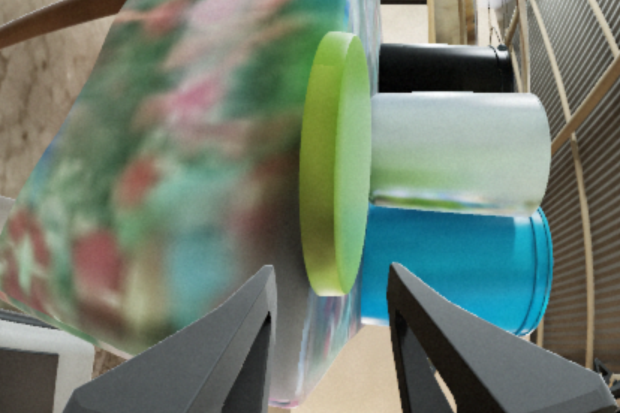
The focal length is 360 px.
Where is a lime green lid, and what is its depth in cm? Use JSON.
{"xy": [327, 157], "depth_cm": 12.5}
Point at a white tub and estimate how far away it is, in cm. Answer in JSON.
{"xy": [476, 148], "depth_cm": 30.6}
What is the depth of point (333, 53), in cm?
14.2
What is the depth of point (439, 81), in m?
0.49
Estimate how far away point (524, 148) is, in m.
0.29
